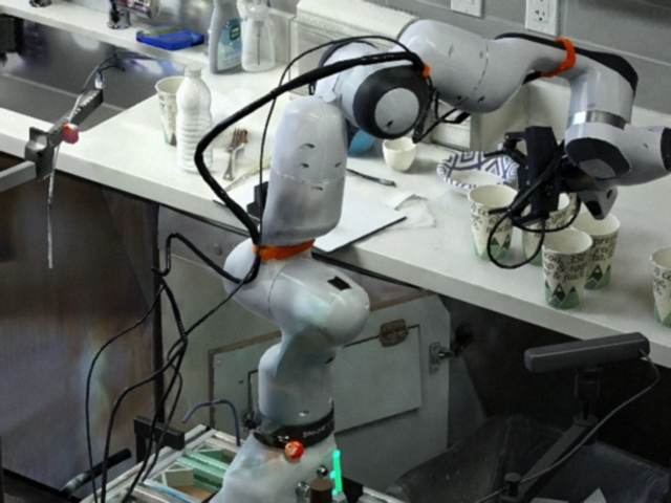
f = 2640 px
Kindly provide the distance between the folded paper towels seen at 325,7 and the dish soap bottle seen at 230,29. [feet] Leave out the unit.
0.8

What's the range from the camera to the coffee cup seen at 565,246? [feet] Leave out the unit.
14.5

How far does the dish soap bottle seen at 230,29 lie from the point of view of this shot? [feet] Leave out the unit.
17.2

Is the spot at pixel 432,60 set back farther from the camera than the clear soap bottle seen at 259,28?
No

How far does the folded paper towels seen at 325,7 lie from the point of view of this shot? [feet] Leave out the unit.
16.8

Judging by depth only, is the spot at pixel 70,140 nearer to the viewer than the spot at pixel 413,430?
Yes

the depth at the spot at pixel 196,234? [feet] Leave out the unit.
15.8

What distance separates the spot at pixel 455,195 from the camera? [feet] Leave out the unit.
15.7

